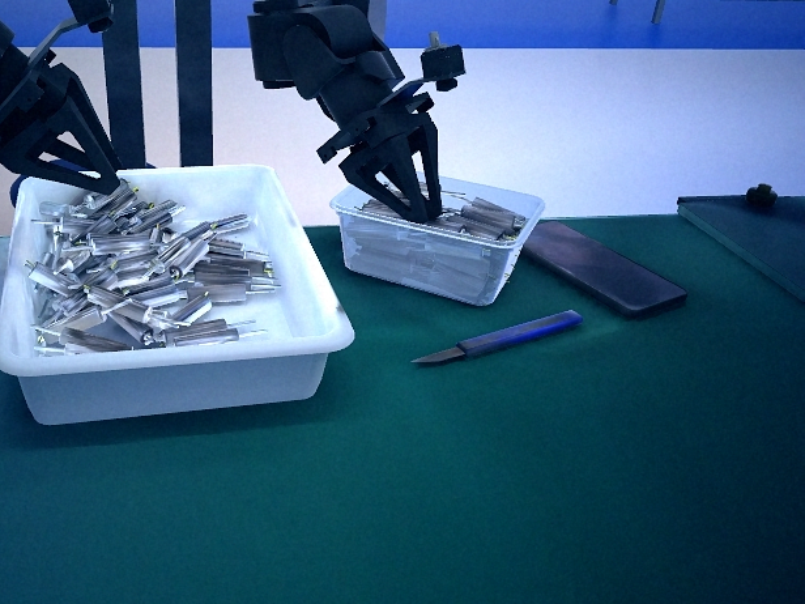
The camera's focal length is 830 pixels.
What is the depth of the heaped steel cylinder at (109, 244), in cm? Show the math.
True size ≈ 8.3 cm
Edges: (61, 249), (154, 241)
Size in pixels = √((154 − 61)² + (249 − 241)²) = 93 px
Distance = focal length × true size ÷ size in pixels = 830 × 8.3 ÷ 93 = 74.1 cm
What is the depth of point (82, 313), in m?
0.641
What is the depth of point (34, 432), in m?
0.574
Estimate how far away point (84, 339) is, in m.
0.631
